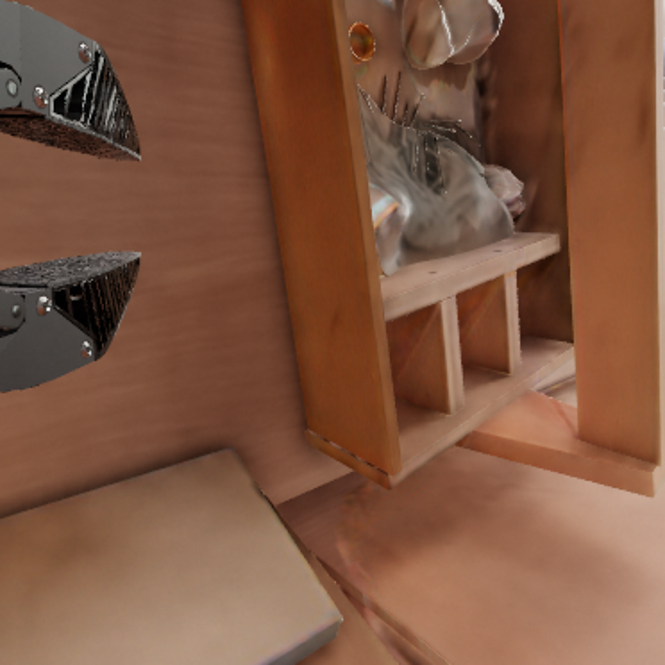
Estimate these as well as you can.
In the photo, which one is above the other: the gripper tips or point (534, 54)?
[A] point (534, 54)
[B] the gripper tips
[A] point (534, 54)
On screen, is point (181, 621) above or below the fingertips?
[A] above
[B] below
[B] below
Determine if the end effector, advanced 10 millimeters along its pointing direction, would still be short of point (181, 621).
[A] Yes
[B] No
[A] Yes
